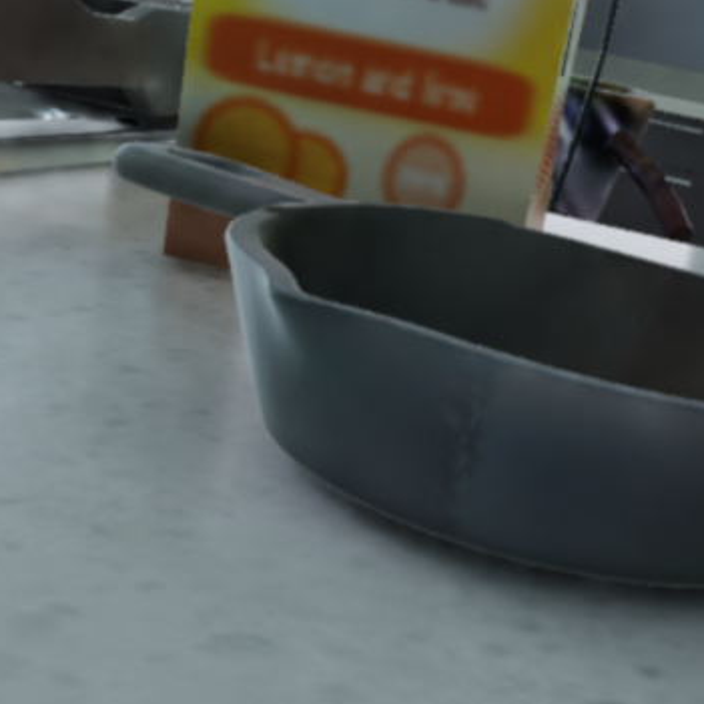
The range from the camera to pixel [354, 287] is 7.5 inches.
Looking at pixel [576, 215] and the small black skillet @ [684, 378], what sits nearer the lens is the small black skillet @ [684, 378].
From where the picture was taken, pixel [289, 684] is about 4.1 inches away.
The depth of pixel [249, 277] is 5.8 inches.
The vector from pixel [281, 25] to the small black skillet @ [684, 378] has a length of 4.0 inches.
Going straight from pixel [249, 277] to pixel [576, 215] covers 38.0 inches.
